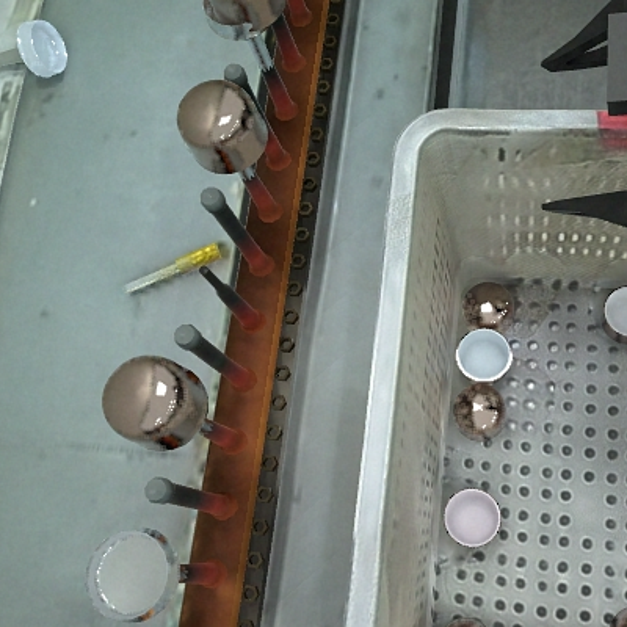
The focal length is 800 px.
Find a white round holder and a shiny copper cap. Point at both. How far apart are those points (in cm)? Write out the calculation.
White round holder: at (41, 57), depth ≈ 79.2 cm
Shiny copper cap: at (204, 115), depth ≈ 52.0 cm
Offset in the image plane ≈ 26.2 cm
Depth offset = 79.2 - 52.0 = 27.2 cm
Straight-line distance = √(offset in the image plane² + depth offset²) = √(26.2² + 27.2²) = 37.8 cm
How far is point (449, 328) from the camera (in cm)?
78.2
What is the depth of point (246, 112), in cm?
52.5
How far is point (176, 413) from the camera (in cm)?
46.8
